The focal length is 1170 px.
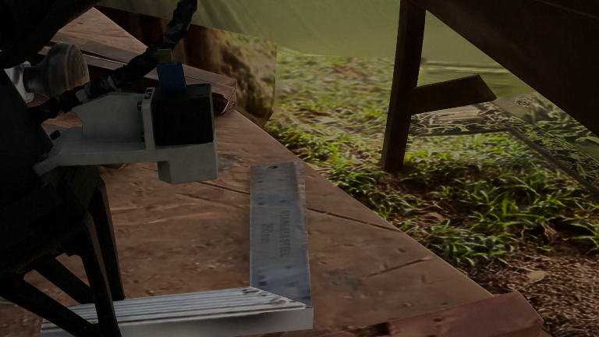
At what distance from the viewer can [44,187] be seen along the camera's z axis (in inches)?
22.11

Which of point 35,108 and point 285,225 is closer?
point 35,108

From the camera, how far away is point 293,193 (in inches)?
32.63

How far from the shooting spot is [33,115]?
0.598 meters

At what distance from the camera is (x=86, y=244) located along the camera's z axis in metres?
0.604

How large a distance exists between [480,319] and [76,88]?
24.3 centimetres

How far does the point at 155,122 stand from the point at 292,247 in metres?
0.167

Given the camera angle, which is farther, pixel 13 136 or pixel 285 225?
pixel 285 225

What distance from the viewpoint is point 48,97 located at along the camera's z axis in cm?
80.0

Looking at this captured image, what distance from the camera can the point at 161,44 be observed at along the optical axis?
23.43 inches

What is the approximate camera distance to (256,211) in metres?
0.798

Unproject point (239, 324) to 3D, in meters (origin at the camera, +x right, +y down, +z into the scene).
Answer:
(-0.032, 0.084, 0.625)

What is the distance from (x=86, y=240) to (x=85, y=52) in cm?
61.2

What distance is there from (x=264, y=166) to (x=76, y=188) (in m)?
0.316

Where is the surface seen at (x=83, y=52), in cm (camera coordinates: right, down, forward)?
(-21.9, -11.8, 118.7)

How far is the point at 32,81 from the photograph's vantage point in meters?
0.804

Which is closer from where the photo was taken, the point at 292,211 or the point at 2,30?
the point at 2,30
